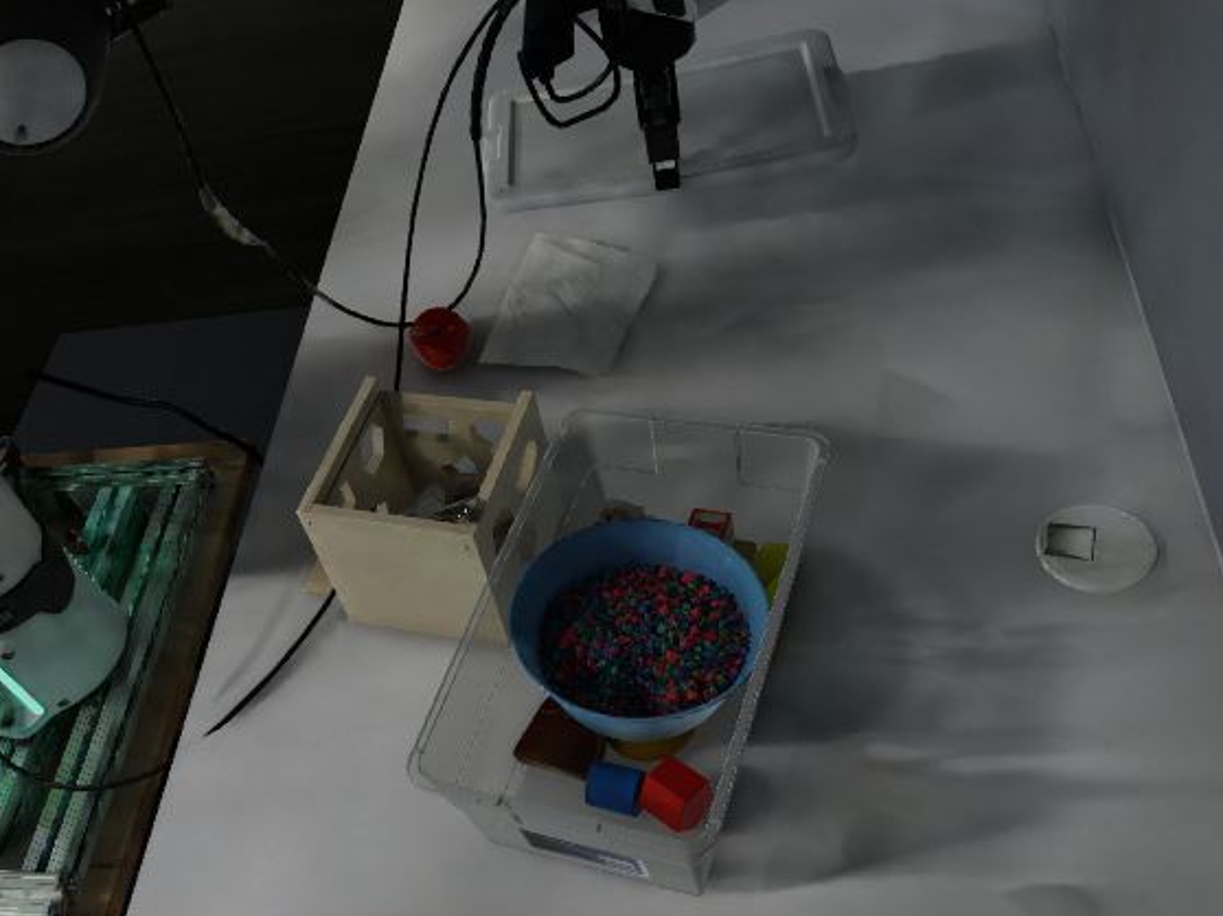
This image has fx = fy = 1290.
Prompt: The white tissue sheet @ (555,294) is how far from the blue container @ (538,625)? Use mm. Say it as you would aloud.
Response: Four hundred thirty-nine millimetres

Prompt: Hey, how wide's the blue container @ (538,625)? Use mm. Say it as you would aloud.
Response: One hundred sixty-four millimetres

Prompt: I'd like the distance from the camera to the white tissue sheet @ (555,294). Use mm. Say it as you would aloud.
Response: One thousand two hundred fifty millimetres

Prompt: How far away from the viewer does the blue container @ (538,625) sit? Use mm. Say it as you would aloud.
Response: Nine hundred twenty-one millimetres

